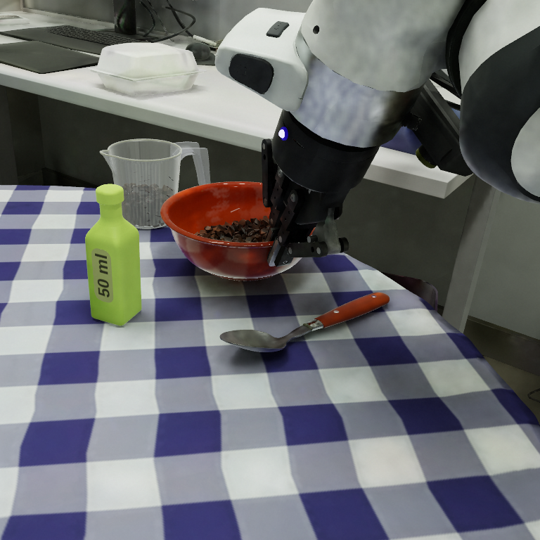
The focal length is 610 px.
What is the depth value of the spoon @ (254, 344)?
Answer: around 51.0 centimeters
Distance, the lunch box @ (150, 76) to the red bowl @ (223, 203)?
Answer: around 68.1 centimeters
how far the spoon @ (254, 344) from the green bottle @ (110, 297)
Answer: around 12.9 centimeters
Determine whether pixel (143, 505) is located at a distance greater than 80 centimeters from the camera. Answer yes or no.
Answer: no
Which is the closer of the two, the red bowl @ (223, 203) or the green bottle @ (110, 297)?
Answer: the green bottle
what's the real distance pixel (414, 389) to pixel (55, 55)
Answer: around 140.4 centimeters
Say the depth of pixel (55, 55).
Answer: around 154.3 centimeters
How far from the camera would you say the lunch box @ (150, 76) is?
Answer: around 123.9 centimeters
